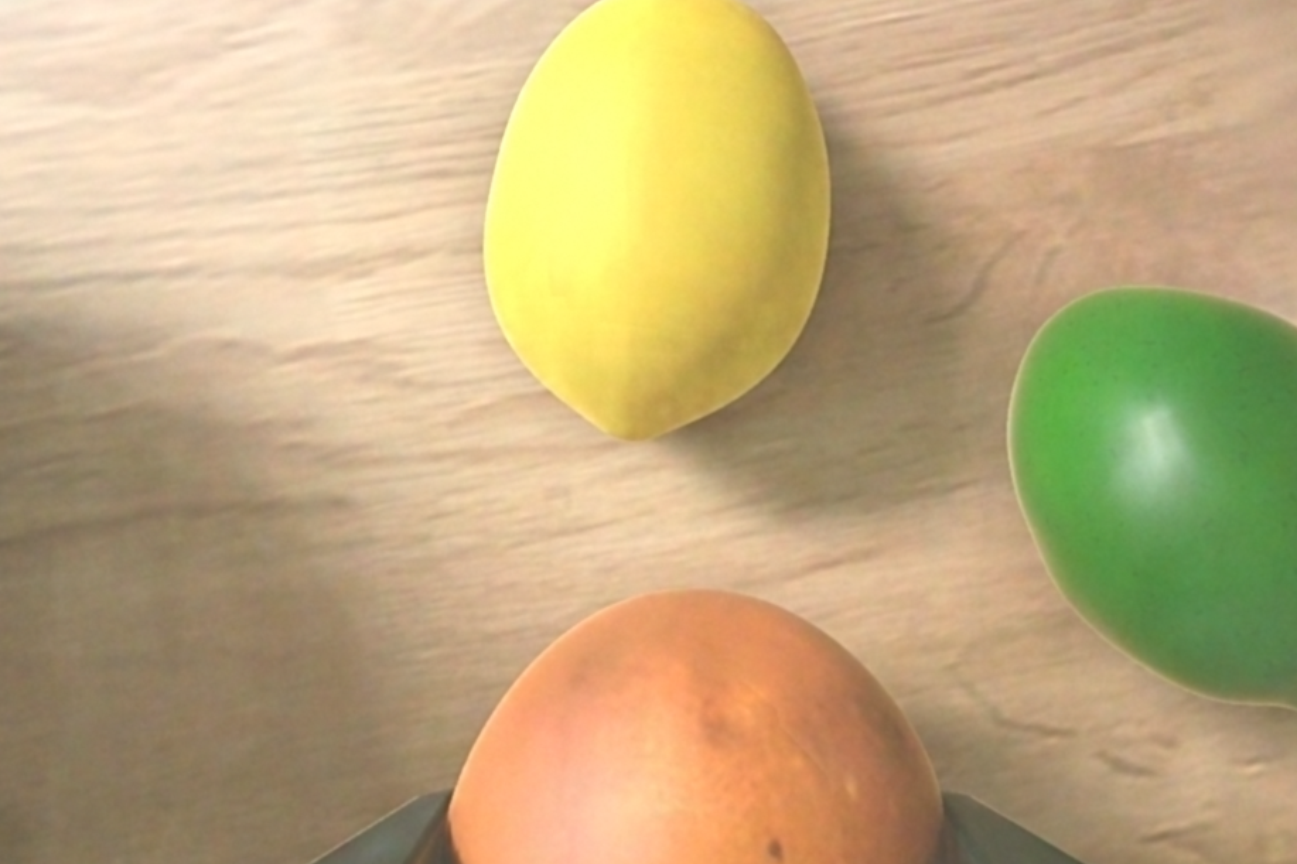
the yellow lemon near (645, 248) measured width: 7 centimetres
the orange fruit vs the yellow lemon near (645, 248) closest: The orange fruit
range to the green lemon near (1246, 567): 16 centimetres
